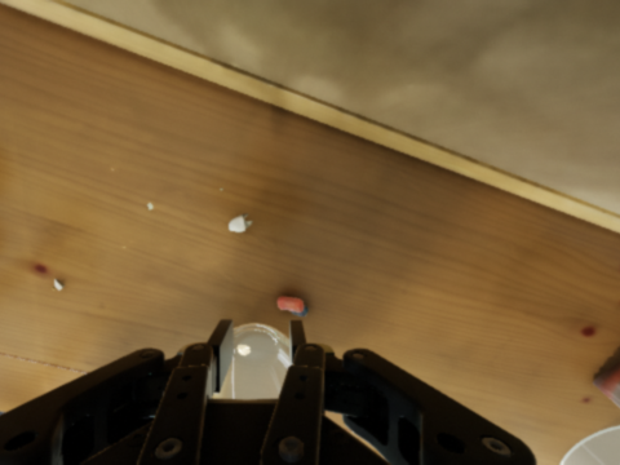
The real-world distance between pixel x=380, y=441 and pixel x=173, y=115 is approximately 22.3 cm.
The real-world distance between pixel x=149, y=287 and pixel x=465, y=105 is approximately 25.8 cm.
The real-world distance between pixel x=22, y=407 and pixel x=345, y=203 is approximately 21.4 cm.
Checking pixel x=229, y=430 against pixel x=345, y=203, the farther from the camera turns out to be pixel x=345, y=203.
The distance between the lens and pixel x=465, y=105 is 11.6 cm.
